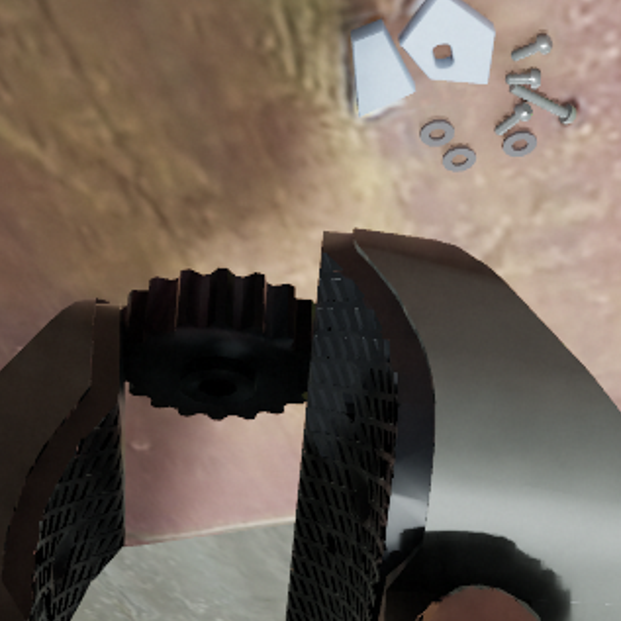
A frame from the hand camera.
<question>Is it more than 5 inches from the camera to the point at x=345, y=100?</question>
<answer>yes</answer>
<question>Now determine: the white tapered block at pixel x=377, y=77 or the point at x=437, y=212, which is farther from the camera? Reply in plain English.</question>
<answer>I think the point at x=437, y=212.</answer>
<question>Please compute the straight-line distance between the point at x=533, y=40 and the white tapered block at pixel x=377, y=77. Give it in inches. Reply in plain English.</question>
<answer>Best guess: 1.4 inches.</answer>
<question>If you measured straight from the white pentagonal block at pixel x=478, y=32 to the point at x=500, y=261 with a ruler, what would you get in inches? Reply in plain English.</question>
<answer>I'd say 3.5 inches.</answer>
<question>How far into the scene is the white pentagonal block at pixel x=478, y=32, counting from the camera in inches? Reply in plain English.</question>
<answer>About 11.1 inches from the camera.</answer>
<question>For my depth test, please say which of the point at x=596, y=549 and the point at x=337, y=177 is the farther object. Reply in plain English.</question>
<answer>The point at x=337, y=177 is more distant.</answer>
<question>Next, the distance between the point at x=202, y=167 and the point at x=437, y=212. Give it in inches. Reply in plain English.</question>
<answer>Approximately 2.5 inches.</answer>
